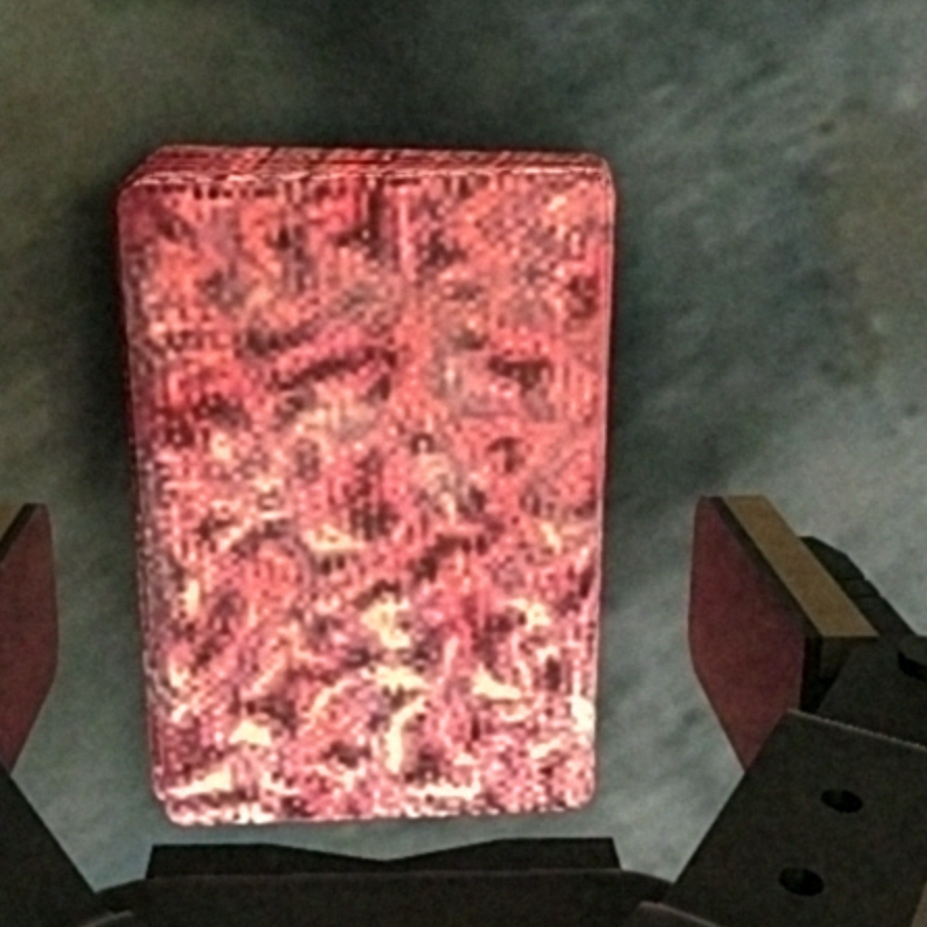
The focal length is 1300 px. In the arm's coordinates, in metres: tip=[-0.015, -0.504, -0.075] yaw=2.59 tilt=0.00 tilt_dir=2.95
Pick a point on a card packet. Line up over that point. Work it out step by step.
Card packet: at (366, 429)
Going straight down, the gripper lands at: (373, 521)
Error right in the picture ≈ -0.001 m
Error up in the picture ≈ 0.013 m
Picture right, in the arm's axes = (cos(yaw), sin(yaw)) = (cos(2.59), sin(2.59)) = (-0.852, 0.524)
Picture up, in the arm's axes = (-sin(yaw), cos(yaw)) = (-0.524, -0.852)
Move = error right × picture right + error up × picture up = -0.001 × (-0.852, 0.524) + 0.013 × (-0.524, -0.852) = (-0.006, -0.012) m
Target = tip + move = (-0.015, -0.504) + (-0.006, -0.012) = (-0.021, -0.516) m
Length of the move = √((-0.006)² + (-0.012)²) = 0.013 m
Lined up to begin with (within 0.02 m)? 0.013 < 0.02, so yes
